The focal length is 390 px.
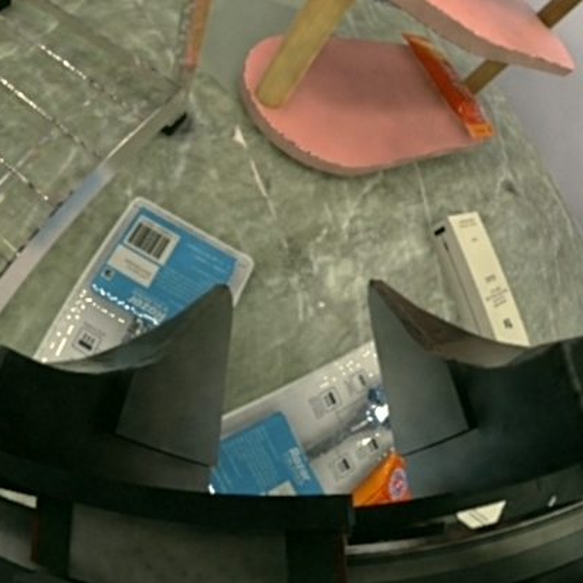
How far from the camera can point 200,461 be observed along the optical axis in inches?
4.12

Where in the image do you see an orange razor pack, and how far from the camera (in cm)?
(461, 105), 42.6 cm

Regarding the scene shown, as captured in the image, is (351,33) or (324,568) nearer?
(324,568)

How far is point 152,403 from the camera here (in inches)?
2.97

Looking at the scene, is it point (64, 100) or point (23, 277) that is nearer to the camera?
point (23, 277)

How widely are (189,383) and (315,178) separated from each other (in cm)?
28.1

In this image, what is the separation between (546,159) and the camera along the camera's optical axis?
0.649m

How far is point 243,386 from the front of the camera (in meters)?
0.264

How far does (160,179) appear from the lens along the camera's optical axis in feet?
0.917

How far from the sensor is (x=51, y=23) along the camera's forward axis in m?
0.265

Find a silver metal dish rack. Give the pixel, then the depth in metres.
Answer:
(193, 27), 0.187 metres

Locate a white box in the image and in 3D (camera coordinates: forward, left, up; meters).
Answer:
[494, 308], at (0.347, -0.198, -0.022)

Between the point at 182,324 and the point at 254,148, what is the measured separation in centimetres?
25.8

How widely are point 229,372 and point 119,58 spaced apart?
0.240m

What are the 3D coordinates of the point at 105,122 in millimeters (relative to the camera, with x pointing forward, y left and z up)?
(270, 154, 131)

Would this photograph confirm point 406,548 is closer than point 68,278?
Yes

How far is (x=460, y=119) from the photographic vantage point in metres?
0.451

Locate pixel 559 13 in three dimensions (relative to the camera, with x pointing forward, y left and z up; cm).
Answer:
(31.8, -34.7, 34.1)

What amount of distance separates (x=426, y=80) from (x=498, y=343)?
1.628ft

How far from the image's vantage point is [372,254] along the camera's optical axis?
0.346 meters
